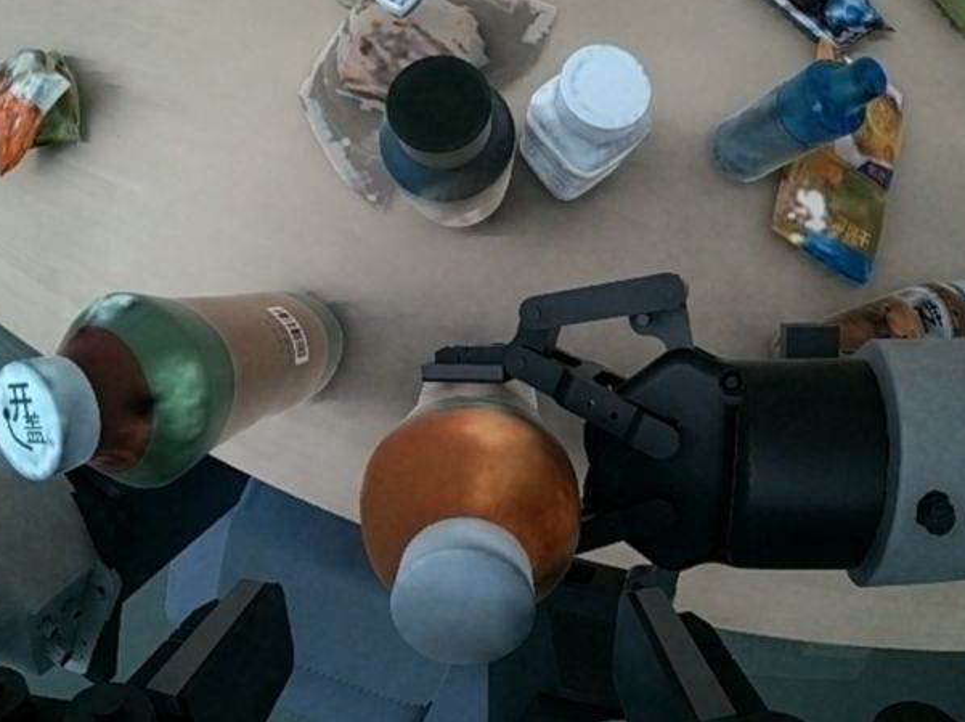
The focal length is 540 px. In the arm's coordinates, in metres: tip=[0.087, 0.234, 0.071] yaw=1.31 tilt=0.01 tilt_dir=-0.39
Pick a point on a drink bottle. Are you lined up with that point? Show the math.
Drink bottle: pixel (268, 348)
Spot straight below the gripper: (452, 607)
Gap right in the image ≈ -0.082 m
Gap up in the image ≈ 0.040 m
Image right, in the arm's axes = (cos(yaw), sin(yaw)) = (cos(1.31), sin(1.31)) = (0.258, 0.966)
Image up, in the arm's axes = (-sin(yaw), cos(yaw)) = (-0.966, 0.258)
Move = gap right * image right + gap up * image up = -0.082 * (0.258, 0.966) + 0.040 * (-0.966, 0.258) = (-0.060, -0.069) m
New position = tip + move = (0.087, 0.234) + (-0.060, -0.069) = (0.027, 0.165) m
Length of the move = sqrt((-0.060)^2 + (-0.069)^2) = 0.091 m
Lined up (within 0.02 m)? 0.091 >= 0.02, so no
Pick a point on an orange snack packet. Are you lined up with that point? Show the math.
Orange snack packet: pixel (18, 87)
Spot straight below the gripper: (452, 607)
Gap right in the image ≈ -0.328 m
Gap up in the image ≈ 0.215 m
Image right, in the arm's axes = (cos(yaw), sin(yaw)) = (cos(1.31), sin(1.31)) = (0.258, 0.966)
Image up, in the arm's axes = (-sin(yaw), cos(yaw)) = (-0.966, 0.258)
Move = gap right * image right + gap up * image up = -0.328 * (0.258, 0.966) + 0.215 * (-0.966, 0.258) = (-0.292, -0.261) m
New position = tip + move = (0.087, 0.234) + (-0.292, -0.261) = (-0.205, -0.027) m
Length of the move = sqrt((-0.292)^2 + (-0.261)^2) = 0.392 m
Lined up (within 0.02 m)? 0.392 >= 0.02, so no
